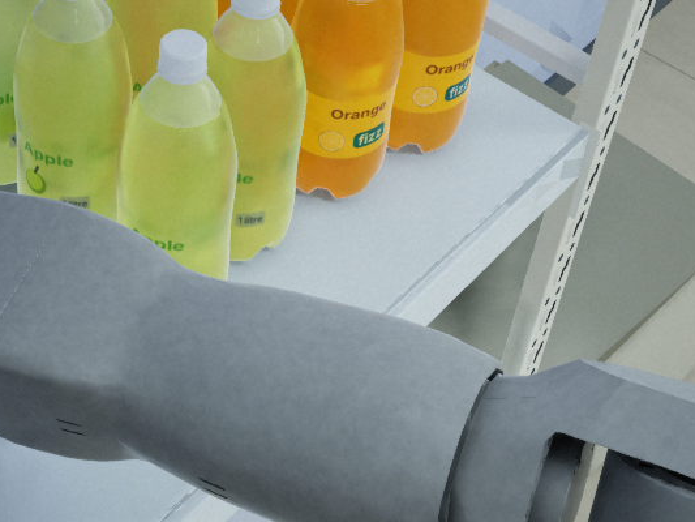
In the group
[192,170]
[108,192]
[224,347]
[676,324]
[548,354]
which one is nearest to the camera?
[224,347]

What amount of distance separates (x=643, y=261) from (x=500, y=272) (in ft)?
0.64

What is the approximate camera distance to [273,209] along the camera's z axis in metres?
1.22

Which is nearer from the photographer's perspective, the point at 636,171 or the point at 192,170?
the point at 192,170

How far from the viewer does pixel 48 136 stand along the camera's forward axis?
1.17m

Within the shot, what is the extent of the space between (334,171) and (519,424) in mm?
586

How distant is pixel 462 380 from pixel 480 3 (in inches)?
23.05

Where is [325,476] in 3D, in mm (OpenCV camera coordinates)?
(-9, 91, 727)

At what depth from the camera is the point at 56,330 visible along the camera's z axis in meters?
0.76

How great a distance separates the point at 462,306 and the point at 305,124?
3.002 ft

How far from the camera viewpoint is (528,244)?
87.80 inches

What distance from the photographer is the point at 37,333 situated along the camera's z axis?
0.76 metres

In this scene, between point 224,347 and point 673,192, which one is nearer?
point 224,347

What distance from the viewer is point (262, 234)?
123.6 centimetres

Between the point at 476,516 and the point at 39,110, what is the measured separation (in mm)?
545

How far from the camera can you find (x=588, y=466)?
0.77 m

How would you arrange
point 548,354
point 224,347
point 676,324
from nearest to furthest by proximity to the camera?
point 224,347, point 548,354, point 676,324

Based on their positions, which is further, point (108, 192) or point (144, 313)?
point (108, 192)

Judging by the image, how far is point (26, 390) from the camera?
76.9cm

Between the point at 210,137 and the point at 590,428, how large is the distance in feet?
1.48

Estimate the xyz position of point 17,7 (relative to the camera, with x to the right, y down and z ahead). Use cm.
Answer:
(-22.5, -17.3, 117.2)

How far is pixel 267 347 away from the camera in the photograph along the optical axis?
743 mm

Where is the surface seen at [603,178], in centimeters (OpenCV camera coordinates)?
(34.8, -11.3, 233.2)
